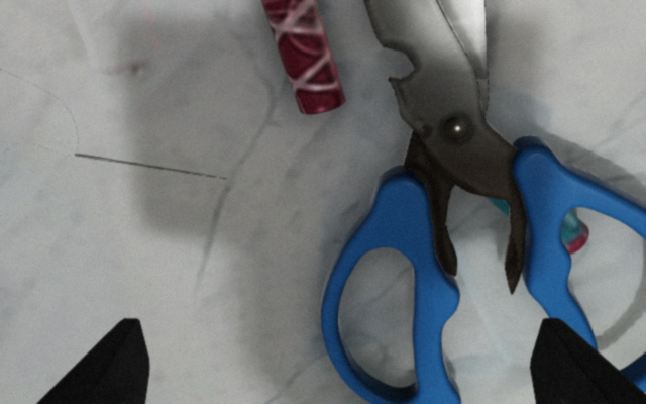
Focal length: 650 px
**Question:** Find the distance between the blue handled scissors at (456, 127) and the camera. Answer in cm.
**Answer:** roughly 19.2 cm

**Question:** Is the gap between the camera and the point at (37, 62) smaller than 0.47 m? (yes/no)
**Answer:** yes

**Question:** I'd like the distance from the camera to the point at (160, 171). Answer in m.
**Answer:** roughly 0.222 m

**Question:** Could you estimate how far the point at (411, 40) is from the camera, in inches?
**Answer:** roughly 7.3 in

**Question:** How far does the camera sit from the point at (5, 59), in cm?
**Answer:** roughly 20.7 cm

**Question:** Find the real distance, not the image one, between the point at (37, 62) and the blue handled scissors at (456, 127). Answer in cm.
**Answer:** roughly 13.4 cm

